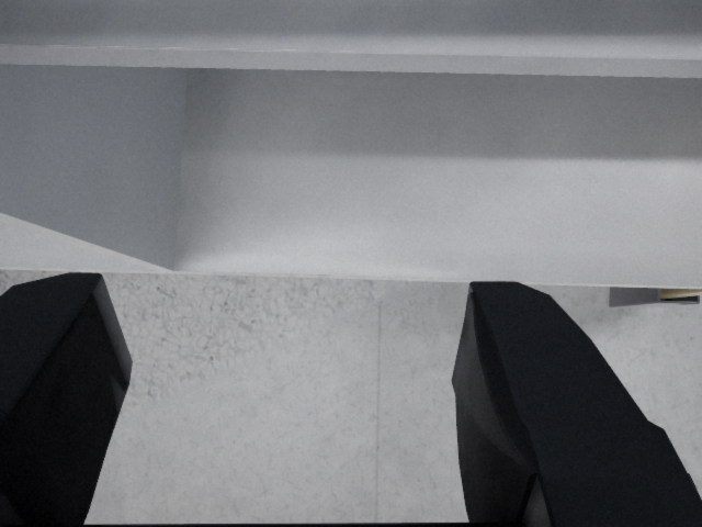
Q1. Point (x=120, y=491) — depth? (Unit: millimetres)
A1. about 428 millimeters

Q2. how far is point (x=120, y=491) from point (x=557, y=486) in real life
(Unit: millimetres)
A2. about 432 millimeters

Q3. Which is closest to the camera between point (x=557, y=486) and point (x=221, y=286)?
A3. point (x=557, y=486)

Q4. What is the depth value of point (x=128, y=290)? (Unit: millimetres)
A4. about 442 millimeters

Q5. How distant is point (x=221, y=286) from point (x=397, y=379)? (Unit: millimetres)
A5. about 141 millimeters

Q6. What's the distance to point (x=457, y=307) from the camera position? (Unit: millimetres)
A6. about 436 millimeters

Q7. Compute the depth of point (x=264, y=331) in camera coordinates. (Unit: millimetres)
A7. about 437 millimeters

